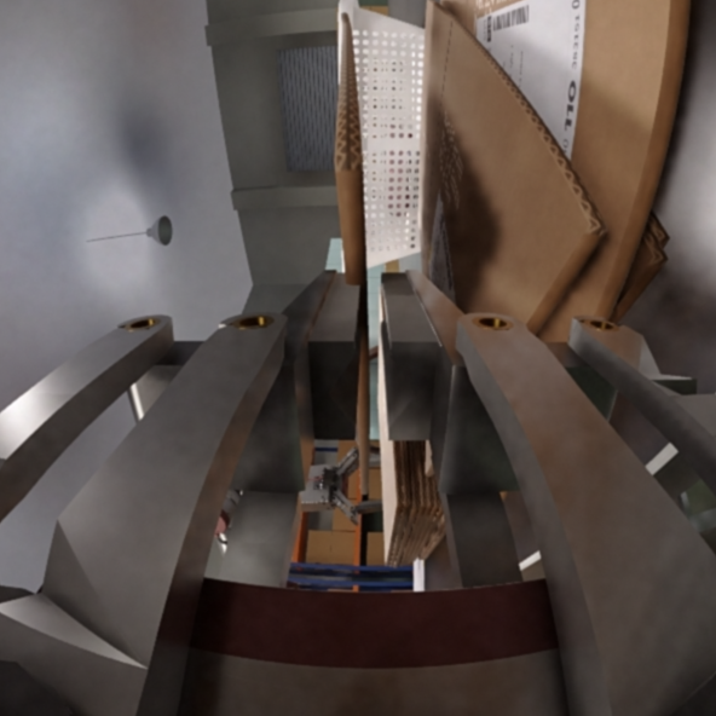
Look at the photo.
Q: Which lies at a shorter distance from the camera: the spot at column 703, row 189 or the spot at column 408, row 491? Tell me briefly.
A: The spot at column 703, row 189 sits closer.
Q: Where along the depth axis is the flat brown mailer box located at column 350, row 138, counting from the camera? Give it in meters. Tell me briefly.
A: The depth is 0.08 metres.
Q: If I'm looking through this camera, how far away is the spot at column 74, row 358? Give it in meters. Tell me briefly.
A: That's 0.04 metres.
Q: Which one's nearer, the spot at column 471, row 336 or the spot at column 634, row 431? Tell me briefly.
A: The spot at column 471, row 336.
Q: The spot at column 642, row 223 and the spot at column 527, row 13: which one is nearer to the camera? Tell me briefly.
A: The spot at column 642, row 223 is closest.
